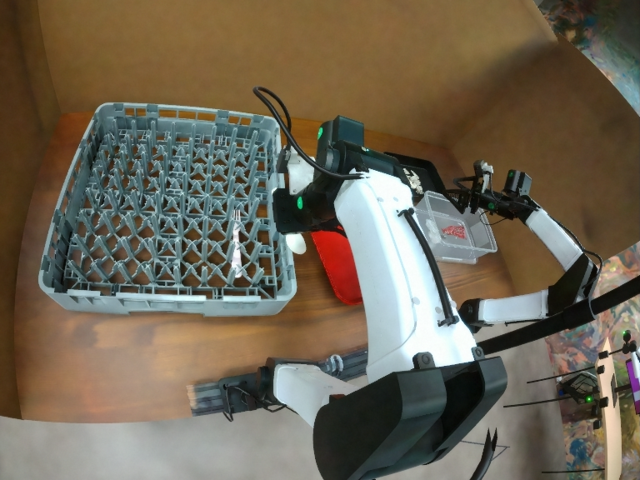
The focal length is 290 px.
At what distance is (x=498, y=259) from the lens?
1030mm

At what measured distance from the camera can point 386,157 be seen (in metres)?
0.281

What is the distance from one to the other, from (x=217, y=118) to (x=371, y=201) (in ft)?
2.011

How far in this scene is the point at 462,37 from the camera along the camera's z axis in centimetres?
68.0

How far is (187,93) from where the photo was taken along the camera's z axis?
69.9cm

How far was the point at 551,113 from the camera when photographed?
784mm

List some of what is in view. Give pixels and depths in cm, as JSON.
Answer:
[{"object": "gray dishwasher rack", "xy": [252, 305], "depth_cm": 52.0}]

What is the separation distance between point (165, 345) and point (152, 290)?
114 mm

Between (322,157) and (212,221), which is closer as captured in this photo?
(322,157)

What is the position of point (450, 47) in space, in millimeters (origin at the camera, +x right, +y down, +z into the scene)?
(427, -632, 718)

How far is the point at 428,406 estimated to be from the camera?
114 millimetres

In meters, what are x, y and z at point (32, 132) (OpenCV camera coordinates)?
(-0.707, -0.264, 0.410)

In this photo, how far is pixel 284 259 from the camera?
59.2 cm

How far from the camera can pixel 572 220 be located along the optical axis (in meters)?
0.765

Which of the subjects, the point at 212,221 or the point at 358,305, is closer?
the point at 212,221

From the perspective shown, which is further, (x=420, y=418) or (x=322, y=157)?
(x=322, y=157)

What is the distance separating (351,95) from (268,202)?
0.488 metres

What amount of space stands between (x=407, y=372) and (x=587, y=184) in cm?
111.5
